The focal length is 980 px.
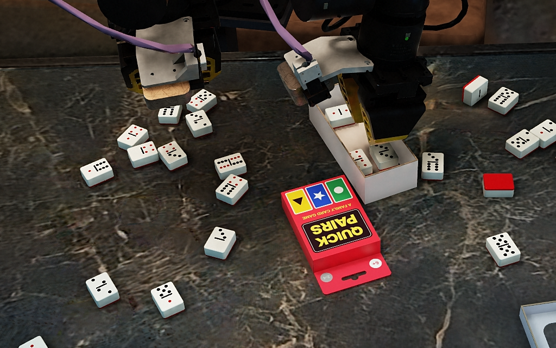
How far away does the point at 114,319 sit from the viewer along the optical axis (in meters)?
0.901

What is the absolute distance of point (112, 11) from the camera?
2.631ft

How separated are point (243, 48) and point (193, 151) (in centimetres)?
49.5

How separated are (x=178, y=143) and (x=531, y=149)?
37.5cm

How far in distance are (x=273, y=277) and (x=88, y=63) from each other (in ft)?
1.345

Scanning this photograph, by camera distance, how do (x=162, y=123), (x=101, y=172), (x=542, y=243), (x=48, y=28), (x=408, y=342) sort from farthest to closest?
(x=48, y=28)
(x=162, y=123)
(x=101, y=172)
(x=542, y=243)
(x=408, y=342)

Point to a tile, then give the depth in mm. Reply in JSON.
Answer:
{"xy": [505, 256], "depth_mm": 906}

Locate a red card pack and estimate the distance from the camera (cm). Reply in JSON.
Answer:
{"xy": [348, 235], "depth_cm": 92.8}

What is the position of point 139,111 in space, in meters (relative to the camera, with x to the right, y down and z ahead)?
(-0.157, -0.070, 1.110)

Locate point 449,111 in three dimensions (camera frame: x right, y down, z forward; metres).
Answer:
(0.188, -0.068, 1.074)

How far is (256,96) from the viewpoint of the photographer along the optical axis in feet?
3.660

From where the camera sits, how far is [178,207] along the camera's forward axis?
39.29 inches

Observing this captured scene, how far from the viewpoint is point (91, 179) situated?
102.0 cm

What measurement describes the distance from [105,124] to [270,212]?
0.781 feet

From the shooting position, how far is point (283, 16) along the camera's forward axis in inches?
48.04

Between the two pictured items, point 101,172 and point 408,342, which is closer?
point 408,342

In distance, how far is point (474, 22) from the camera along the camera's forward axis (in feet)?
4.717

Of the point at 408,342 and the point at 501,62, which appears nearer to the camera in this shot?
the point at 408,342

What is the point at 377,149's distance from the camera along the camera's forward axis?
101.8 cm
